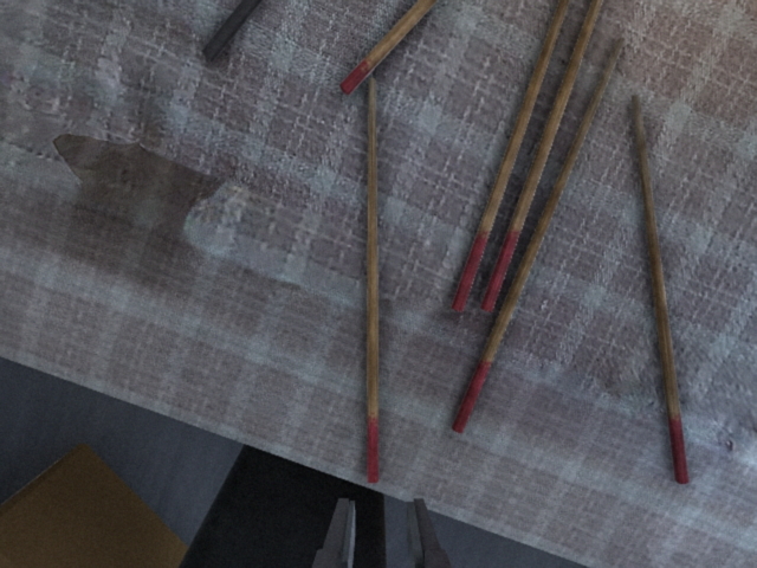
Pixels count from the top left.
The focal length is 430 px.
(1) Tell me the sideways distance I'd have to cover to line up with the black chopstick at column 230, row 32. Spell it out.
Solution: Seven centimetres to the left.
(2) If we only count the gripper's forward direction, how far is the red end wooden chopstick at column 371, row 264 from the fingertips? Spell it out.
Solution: Five centimetres.
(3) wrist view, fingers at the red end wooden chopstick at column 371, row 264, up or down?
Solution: Up.
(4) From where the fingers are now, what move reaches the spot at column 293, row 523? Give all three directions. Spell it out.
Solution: Seven centimetres to the left; ten centimetres down; nineteen centimetres forward.
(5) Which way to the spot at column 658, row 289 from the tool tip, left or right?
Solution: Right.
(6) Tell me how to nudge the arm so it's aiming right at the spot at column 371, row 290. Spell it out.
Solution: Zero centimetres to the left; nine centimetres up.
